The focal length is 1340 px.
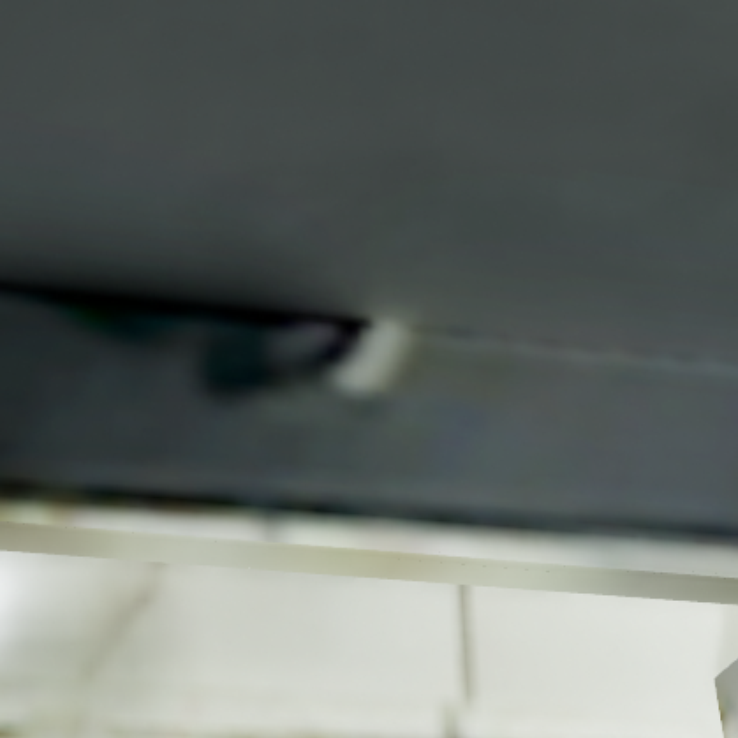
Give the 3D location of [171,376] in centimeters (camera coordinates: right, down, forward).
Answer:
(-9.5, 0.3, 64.5)

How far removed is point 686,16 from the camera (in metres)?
0.865

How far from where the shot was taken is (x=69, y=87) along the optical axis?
2.395 ft

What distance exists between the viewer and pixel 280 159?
732mm

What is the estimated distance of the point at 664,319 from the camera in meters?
0.725

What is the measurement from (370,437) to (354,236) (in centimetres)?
12.3

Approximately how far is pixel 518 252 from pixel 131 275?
210mm

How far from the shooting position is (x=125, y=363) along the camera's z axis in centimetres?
64.3

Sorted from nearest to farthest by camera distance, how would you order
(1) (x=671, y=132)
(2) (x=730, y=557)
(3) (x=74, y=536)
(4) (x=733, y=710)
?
(3) (x=74, y=536)
(2) (x=730, y=557)
(1) (x=671, y=132)
(4) (x=733, y=710)

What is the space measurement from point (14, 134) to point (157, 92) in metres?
0.084

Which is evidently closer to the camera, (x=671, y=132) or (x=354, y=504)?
(x=354, y=504)

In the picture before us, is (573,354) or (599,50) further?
(599,50)

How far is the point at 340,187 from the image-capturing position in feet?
2.394

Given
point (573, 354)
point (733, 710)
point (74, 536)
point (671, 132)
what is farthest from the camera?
point (733, 710)

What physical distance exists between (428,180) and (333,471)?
19.6 centimetres

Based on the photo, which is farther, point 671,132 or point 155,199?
point 671,132

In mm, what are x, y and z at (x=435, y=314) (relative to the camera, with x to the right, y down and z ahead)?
(35, -28, 696)

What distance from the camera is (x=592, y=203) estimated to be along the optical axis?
0.760 metres

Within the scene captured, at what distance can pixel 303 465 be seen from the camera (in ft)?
2.077

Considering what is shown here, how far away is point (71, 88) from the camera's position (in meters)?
0.729

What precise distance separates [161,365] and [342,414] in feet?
0.299

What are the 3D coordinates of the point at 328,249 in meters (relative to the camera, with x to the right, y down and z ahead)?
(-0.021, -0.063, 0.705)

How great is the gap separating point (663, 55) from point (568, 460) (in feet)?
1.023
